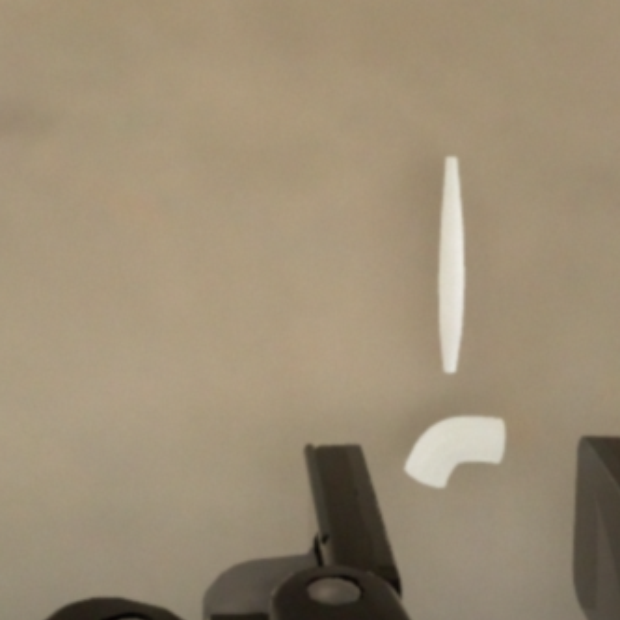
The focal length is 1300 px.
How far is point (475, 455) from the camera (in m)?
0.173
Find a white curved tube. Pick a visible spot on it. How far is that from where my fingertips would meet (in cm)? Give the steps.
Where the fingertips would meet: at (466, 515), depth: about 16.3 cm
White curved tube: at (453, 434), depth: about 17.2 cm
Ahead = object depth - fingertip depth = 17.2 - 16.3 = 0.9 cm
Right of the fingertips: about 0.0 cm
Down from the fingertips: about -0.8 cm
Total distance = sqrt(ahead^2 + right^2 + down^2) = sqrt(0.9^2 + 0.0^2 + (-0.8)^2) = 1.2 cm
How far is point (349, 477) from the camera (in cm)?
14.9
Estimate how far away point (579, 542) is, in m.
0.161
